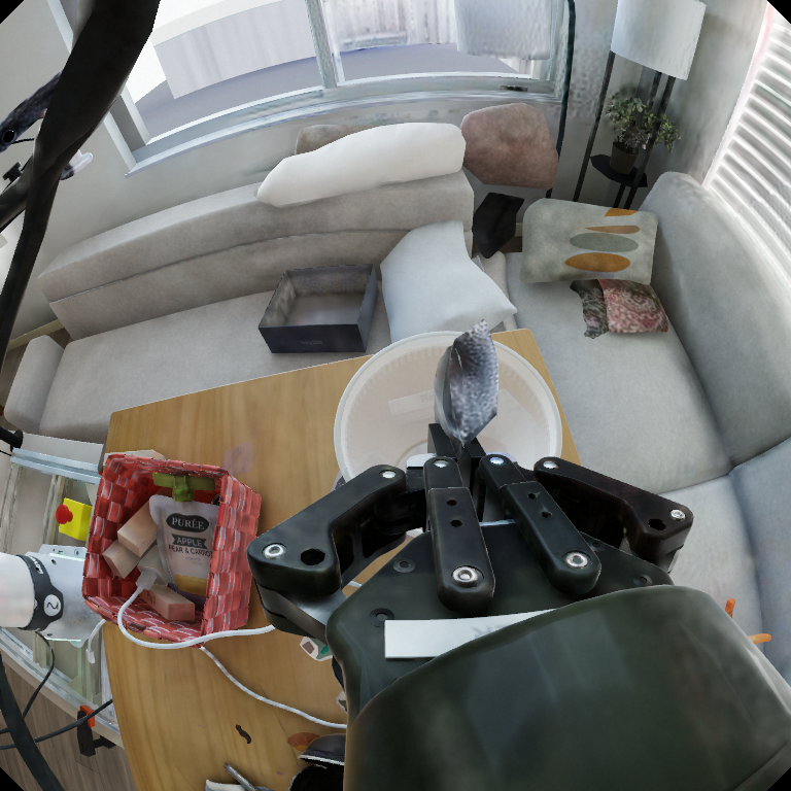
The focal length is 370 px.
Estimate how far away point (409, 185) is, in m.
1.002
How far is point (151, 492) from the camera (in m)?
0.297
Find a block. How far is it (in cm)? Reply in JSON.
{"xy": [132, 539], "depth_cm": 23.4}
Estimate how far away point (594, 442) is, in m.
0.823
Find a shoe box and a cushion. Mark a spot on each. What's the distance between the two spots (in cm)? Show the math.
Shoe box: at (312, 314), depth ≈ 118.0 cm
Cushion: at (620, 248), depth ≈ 92.6 cm
Offset in the image plane ≈ 96.4 cm
Depth offset = 118.0 - 92.6 = 25.4 cm
Total distance = √(offset in the image plane² + depth offset²) = √(96.4² + 25.4²) = 99.7 cm
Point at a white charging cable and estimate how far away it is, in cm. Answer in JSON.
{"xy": [175, 646], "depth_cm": 17.6}
